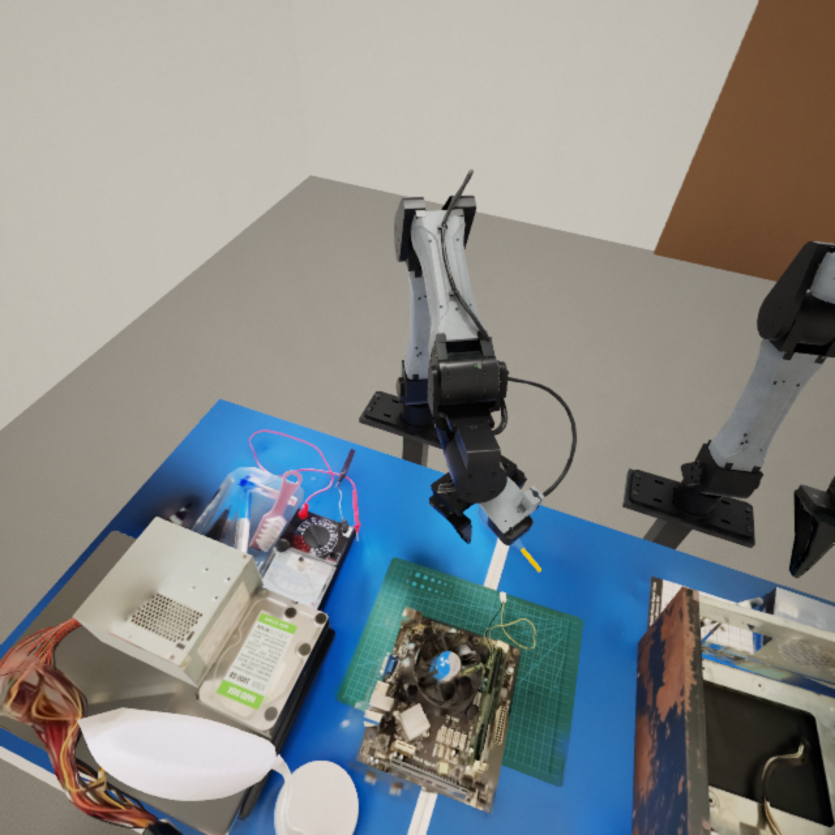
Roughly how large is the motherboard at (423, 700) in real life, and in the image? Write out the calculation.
True span ≈ 17.6 cm
Edges: (375, 683), (507, 731)
Span in pixels = √((507 − 375)² + (731 − 683)²) = 140 px
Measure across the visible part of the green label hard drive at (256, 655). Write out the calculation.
True span ≈ 10.7 cm
Edges: (227, 640), (302, 678)
Span in pixels = √((302 − 227)² + (678 − 640)²) = 84 px
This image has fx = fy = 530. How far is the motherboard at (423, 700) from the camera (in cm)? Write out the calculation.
Depth = focal length × true span ÷ span in pixels = 530 × 17.6 ÷ 140 = 66.6 cm
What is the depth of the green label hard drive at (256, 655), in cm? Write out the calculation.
Depth = focal length × true span ÷ span in pixels = 530 × 10.7 ÷ 84 = 67.5 cm
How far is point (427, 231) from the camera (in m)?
0.637
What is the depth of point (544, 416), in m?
2.029
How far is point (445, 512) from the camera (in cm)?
68.5
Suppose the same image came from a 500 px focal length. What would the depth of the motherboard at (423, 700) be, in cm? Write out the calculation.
Depth = focal length × true span ÷ span in pixels = 500 × 17.6 ÷ 140 = 62.9 cm
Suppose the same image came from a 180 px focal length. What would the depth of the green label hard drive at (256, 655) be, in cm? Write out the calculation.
Depth = focal length × true span ÷ span in pixels = 180 × 10.7 ÷ 84 = 22.9 cm
